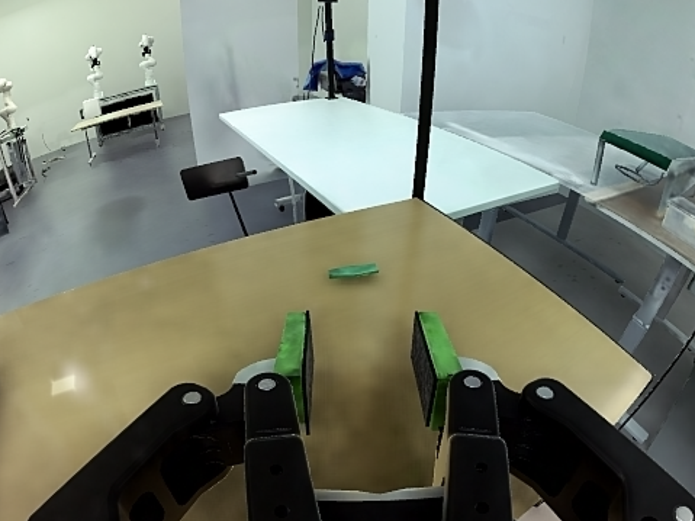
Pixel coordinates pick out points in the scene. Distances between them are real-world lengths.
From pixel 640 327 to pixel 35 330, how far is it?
1.45 meters

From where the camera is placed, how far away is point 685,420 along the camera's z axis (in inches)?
37.08

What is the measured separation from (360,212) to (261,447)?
197 mm

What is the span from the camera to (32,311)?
0.16m

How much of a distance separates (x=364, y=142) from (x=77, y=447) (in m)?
1.01

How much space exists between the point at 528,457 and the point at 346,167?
80.5 centimetres

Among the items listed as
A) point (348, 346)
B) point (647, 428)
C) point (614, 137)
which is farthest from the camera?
point (647, 428)

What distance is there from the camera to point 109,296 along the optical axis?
6.66 inches

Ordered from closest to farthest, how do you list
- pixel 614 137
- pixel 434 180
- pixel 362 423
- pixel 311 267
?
pixel 362 423, pixel 311 267, pixel 434 180, pixel 614 137

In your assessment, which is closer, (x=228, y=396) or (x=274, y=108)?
(x=228, y=396)

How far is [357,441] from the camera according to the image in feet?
0.36

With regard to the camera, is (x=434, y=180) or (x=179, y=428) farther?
(x=434, y=180)

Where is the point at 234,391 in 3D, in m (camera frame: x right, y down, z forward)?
(-0.030, 0.034, 0.091)

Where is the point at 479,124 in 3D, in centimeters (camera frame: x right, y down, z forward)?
(64.6, -67.8, 166.7)

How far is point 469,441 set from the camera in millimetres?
63

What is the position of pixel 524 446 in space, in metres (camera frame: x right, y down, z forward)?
(0.045, 0.047, 0.078)

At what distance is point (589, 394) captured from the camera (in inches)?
4.82

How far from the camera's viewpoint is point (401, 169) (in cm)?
83.9

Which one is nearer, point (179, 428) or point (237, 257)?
point (179, 428)

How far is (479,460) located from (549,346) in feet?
0.36

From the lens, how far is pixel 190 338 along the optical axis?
0.484 feet

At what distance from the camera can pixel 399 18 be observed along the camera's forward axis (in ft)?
5.19

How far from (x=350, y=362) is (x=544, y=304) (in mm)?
106
